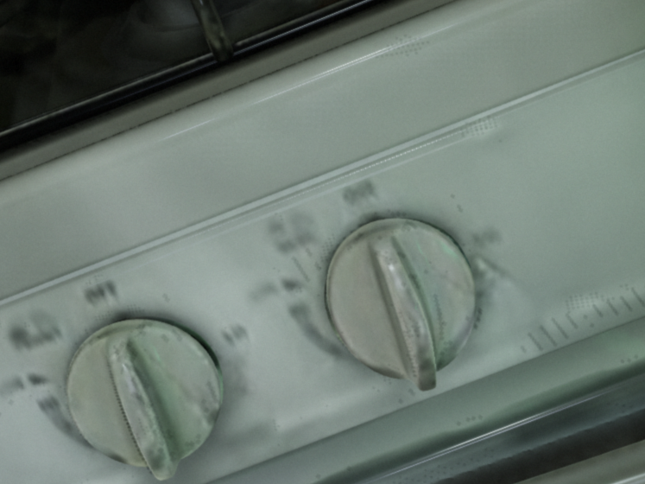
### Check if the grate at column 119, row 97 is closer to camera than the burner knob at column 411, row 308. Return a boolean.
false

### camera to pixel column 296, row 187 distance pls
0.33 metres

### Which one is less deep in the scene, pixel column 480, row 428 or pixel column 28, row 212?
pixel column 28, row 212

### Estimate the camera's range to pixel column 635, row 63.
0.33 metres

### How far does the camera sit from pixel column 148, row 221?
0.33 metres

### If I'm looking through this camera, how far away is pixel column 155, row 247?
0.34 metres

